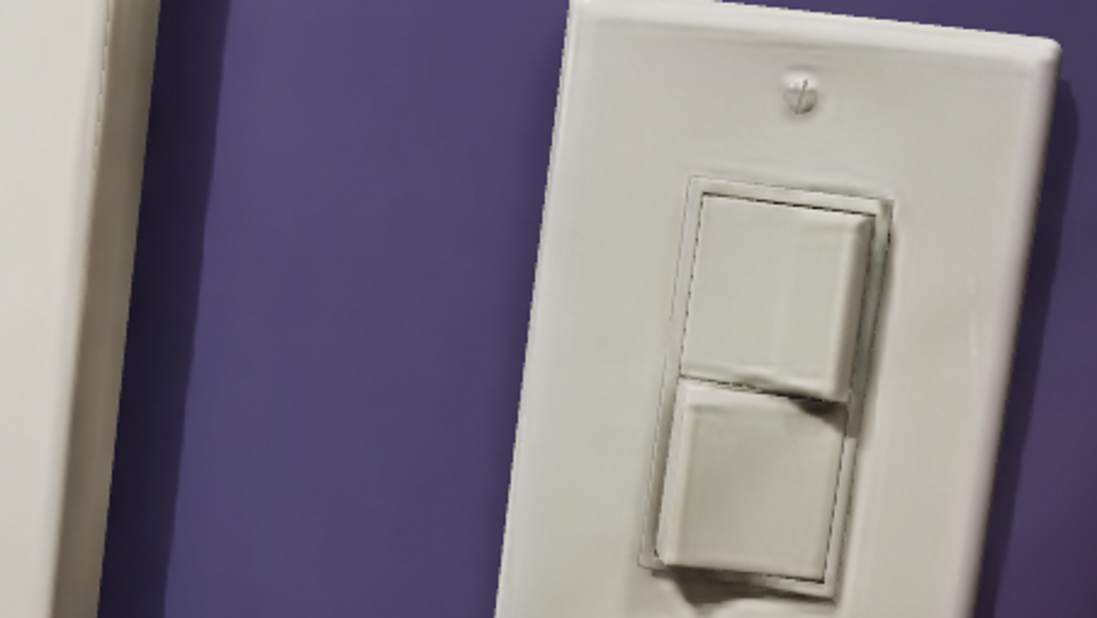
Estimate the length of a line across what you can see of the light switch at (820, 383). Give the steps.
Actual span ≈ 7.9 cm
Opposite edges: (528, 342), (1006, 410)
Span in pixels = √((1006 − 528)² + (410 − 342)²) = 483 px
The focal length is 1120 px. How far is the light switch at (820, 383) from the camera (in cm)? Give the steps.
Depth = focal length × actual span ÷ span in pixels = 1120 × 7.9 ÷ 483 = 18.3 cm
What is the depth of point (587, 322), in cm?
19.0
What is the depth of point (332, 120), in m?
0.203
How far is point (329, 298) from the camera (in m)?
0.204
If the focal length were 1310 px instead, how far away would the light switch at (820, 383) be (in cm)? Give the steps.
Depth = focal length × actual span ÷ span in pixels = 1310 × 7.9 ÷ 483 = 21.4 cm
